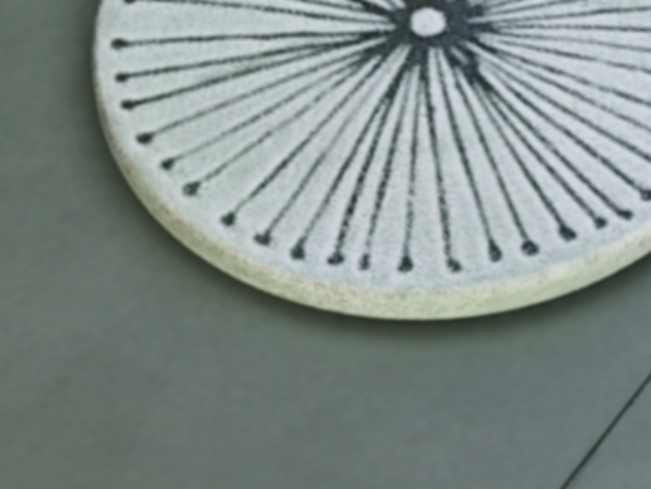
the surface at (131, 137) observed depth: 0.55 m
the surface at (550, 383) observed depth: 0.52 m
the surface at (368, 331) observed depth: 0.53 m
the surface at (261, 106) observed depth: 0.55 m
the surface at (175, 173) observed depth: 0.54 m
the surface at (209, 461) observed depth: 0.52 m
